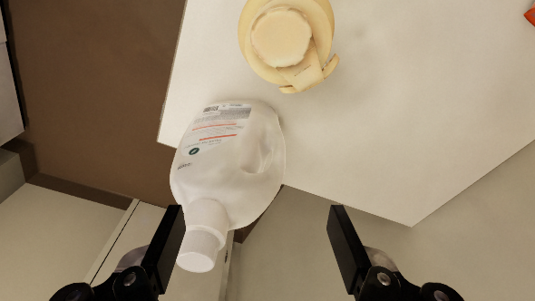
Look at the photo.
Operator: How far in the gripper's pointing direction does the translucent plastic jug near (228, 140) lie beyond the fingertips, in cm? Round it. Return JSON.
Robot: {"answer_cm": 19}
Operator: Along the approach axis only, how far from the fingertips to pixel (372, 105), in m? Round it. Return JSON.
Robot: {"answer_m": 0.32}
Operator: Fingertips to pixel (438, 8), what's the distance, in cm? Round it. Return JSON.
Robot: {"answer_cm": 43}
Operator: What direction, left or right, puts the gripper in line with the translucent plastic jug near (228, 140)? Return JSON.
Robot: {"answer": "left"}
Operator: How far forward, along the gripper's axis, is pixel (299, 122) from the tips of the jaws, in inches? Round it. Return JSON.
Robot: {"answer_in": 13}
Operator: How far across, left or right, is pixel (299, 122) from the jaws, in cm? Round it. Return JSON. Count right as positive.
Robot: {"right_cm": 10}
